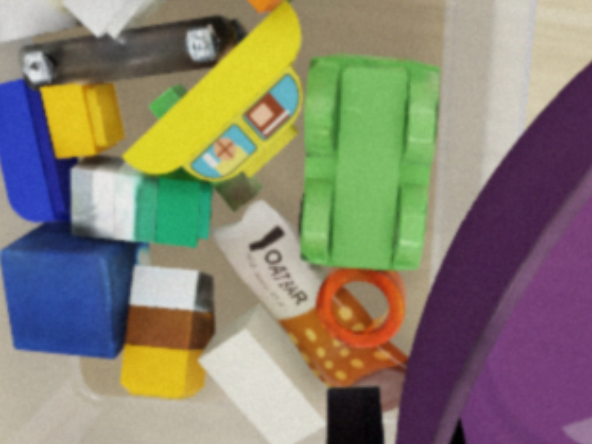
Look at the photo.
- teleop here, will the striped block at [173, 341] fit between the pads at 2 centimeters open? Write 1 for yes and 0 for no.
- 0
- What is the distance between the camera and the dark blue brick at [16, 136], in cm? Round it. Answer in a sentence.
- The depth is 34 centimeters.
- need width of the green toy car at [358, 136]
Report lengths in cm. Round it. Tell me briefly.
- 6 centimeters or so.
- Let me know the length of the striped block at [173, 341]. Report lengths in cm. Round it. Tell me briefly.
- Best guess, 6 centimeters.
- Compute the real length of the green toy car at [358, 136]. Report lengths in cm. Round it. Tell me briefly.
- Maybe 9 centimeters.
